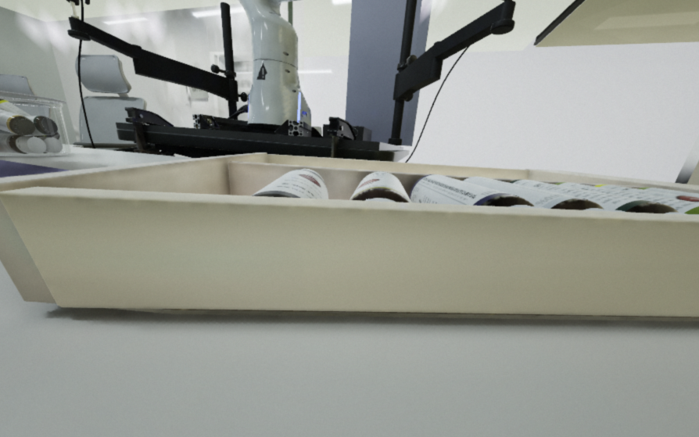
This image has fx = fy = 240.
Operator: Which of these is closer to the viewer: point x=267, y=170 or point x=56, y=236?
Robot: point x=56, y=236
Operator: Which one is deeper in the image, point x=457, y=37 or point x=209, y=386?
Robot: point x=457, y=37
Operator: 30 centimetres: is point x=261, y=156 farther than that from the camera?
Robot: no
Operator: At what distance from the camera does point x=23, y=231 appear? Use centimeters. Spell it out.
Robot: four centimetres
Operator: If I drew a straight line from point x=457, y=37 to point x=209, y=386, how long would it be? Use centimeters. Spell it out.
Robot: sixty-three centimetres
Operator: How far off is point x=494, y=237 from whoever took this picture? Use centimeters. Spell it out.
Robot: five centimetres
